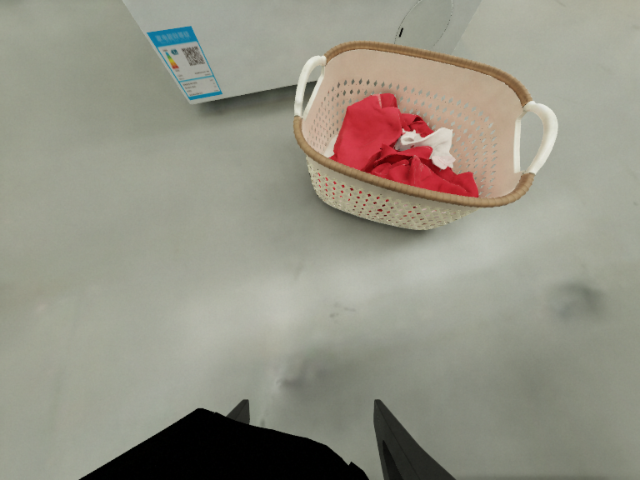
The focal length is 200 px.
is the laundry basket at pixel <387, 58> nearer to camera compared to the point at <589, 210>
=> Yep.
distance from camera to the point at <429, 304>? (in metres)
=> 0.33m.
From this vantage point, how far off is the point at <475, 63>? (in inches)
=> 11in.
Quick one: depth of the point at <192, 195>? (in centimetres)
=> 39cm.
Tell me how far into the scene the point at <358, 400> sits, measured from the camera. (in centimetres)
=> 29cm.
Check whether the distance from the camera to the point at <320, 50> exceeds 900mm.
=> Nope.
